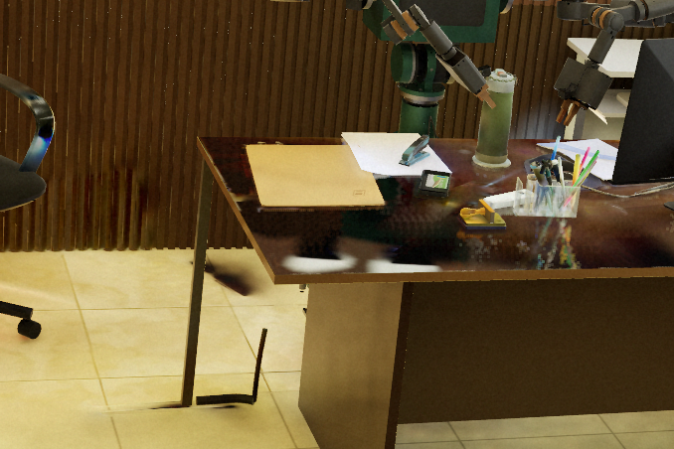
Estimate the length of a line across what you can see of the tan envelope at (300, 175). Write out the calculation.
Actual size: about 29.8 cm
Edges: (253, 175), (373, 175)
Size in pixels = 373 - 253 = 120 px
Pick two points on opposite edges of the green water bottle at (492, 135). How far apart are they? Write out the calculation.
Actual size: about 18.9 cm
Edges: (490, 163), (497, 92)
Size in pixels = sqrt((497 - 490)^2 + (163 - 92)^2) = 71 px
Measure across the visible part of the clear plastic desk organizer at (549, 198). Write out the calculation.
Actual size: about 15.4 cm
Edges: (515, 196), (578, 199)
Size in pixels = sqrt((578 - 515)^2 + (199 - 196)^2) = 63 px
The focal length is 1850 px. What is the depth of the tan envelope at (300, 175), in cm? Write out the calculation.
Distance = focal length * actual size / size in pixels = 1850 * 29.8 / 120 = 459.4 cm
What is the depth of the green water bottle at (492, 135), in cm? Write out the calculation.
Distance = focal length * actual size / size in pixels = 1850 * 18.9 / 71 = 492.5 cm
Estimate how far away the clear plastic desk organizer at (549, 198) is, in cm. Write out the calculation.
Distance = focal length * actual size / size in pixels = 1850 * 15.4 / 63 = 452.2 cm
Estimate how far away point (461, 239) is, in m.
4.27
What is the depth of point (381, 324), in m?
4.29
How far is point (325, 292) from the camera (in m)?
4.74
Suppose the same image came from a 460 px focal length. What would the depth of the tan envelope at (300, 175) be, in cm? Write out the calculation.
Distance = focal length * actual size / size in pixels = 460 * 29.8 / 120 = 114.2 cm
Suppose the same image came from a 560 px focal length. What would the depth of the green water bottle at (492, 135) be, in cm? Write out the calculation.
Distance = focal length * actual size / size in pixels = 560 * 18.9 / 71 = 149.1 cm
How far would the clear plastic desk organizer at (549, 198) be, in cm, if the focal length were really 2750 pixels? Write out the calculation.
Distance = focal length * actual size / size in pixels = 2750 * 15.4 / 63 = 672.2 cm
